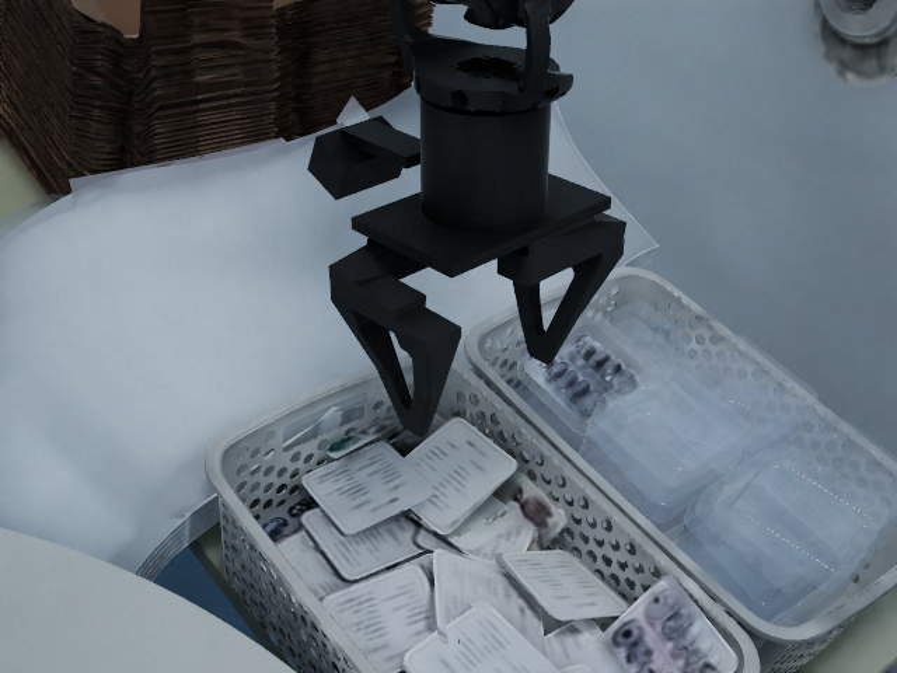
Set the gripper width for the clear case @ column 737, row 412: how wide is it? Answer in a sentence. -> From the image, the width of the clear case @ column 737, row 412 is estimated at 0.076 m.
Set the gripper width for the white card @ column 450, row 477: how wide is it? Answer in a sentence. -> From the image, the width of the white card @ column 450, row 477 is estimated at 0.068 m.
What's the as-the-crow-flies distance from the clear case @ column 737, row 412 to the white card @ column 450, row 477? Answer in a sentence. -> The clear case @ column 737, row 412 and the white card @ column 450, row 477 are 0.178 m apart.
